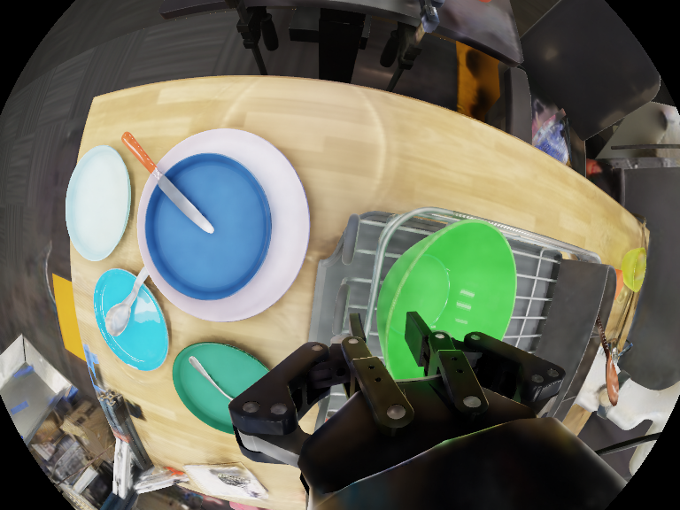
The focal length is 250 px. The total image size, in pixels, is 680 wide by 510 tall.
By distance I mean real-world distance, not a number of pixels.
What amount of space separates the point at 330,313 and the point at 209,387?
0.239 m

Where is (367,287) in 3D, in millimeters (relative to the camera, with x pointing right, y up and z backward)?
(33, -39, -300)

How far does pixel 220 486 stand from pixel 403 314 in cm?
60.3

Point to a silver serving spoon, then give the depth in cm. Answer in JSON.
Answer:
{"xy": [117, 320], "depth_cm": 29.5}

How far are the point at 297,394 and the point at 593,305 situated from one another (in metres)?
0.357

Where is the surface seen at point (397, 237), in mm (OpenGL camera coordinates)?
(67, 20, -292)

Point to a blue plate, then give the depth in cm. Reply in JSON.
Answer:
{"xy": [238, 255], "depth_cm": 30.2}

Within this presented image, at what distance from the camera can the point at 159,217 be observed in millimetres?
285

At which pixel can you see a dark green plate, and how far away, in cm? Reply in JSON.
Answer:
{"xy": [189, 382], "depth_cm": 32.2}

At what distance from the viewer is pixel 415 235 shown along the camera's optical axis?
292mm

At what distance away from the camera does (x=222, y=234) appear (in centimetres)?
29.6

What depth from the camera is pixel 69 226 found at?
0.258 meters

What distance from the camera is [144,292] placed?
0.299 meters

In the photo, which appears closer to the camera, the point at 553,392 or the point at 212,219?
the point at 553,392

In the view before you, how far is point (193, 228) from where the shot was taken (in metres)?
0.292

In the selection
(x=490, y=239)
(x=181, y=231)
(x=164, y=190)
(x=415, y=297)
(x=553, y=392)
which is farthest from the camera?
(x=181, y=231)

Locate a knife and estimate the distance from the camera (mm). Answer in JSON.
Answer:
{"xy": [204, 222], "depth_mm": 288}

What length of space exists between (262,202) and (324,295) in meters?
0.135

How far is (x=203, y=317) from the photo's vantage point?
0.293 m

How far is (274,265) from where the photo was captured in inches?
12.06

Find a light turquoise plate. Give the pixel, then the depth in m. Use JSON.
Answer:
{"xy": [102, 220], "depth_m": 0.276}

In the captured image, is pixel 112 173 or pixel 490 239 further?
pixel 112 173
